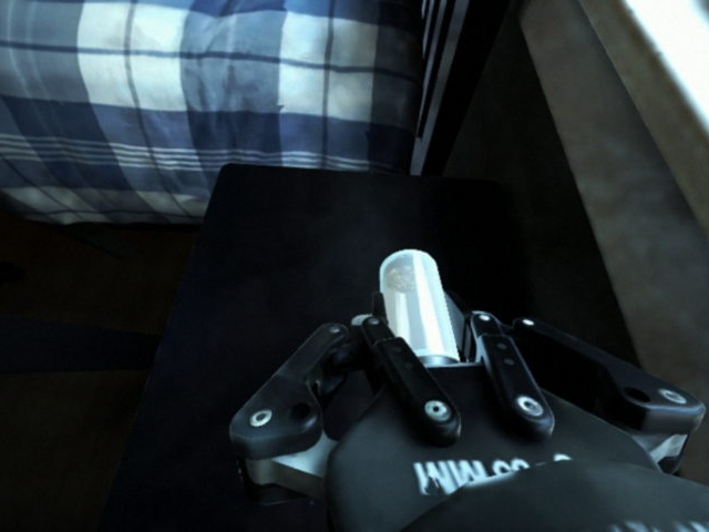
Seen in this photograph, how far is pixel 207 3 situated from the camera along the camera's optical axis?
1.445 ft

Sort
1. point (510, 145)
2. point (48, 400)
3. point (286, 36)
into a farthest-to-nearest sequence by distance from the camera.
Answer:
point (48, 400)
point (286, 36)
point (510, 145)

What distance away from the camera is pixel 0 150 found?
0.51m

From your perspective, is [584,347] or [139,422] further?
[139,422]

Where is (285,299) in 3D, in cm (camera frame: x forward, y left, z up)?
(27.0, 6.9, -3.6)

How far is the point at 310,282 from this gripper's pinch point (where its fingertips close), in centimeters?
14.0

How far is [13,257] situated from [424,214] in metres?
1.56

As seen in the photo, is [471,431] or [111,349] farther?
[111,349]

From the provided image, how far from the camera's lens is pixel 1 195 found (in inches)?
22.85

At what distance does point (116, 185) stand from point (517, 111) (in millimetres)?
714

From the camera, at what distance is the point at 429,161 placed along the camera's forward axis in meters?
0.46

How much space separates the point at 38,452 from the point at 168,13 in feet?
3.95

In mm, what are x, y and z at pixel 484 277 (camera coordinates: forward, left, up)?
(271, -153, -13)

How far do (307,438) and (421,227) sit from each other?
0.27m

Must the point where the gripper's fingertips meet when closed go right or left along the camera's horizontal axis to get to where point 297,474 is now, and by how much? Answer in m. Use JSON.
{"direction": "left", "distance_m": 0.055}

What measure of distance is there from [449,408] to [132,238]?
1.36 m

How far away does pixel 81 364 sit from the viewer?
504mm

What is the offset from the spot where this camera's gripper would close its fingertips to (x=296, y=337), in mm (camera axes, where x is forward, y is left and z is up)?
(90, 95, -46)

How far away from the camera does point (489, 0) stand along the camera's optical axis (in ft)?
0.82

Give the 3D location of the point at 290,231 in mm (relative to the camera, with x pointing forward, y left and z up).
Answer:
(301, 71, 41)

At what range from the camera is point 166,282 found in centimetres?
100.8

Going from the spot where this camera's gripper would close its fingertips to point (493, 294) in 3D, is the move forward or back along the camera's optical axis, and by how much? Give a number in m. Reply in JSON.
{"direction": "forward", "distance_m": 0.098}

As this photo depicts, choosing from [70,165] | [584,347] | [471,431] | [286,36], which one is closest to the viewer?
[471,431]

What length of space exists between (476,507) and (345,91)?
50.9cm

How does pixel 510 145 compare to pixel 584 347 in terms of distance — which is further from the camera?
pixel 510 145

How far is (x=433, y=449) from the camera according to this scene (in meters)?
0.06

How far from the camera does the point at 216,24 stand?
42.3cm
